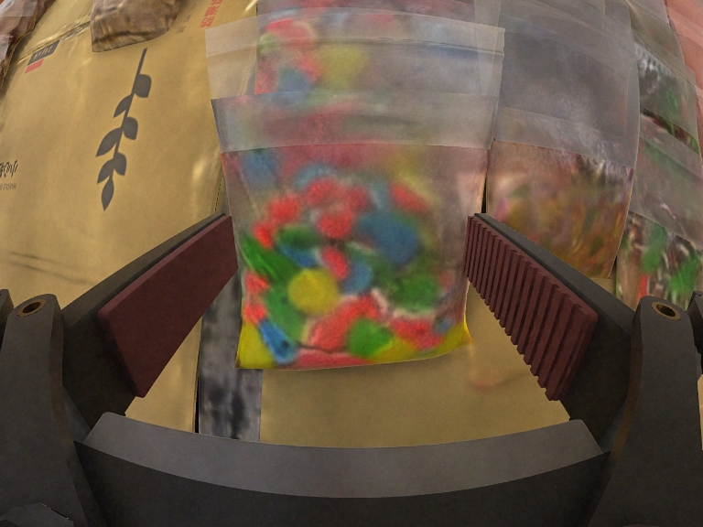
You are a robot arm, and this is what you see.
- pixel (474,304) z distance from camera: 7.4 inches.
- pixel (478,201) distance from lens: 6.3 inches.
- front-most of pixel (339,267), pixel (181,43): Pixel (339,267).
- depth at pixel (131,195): 8.5 inches.
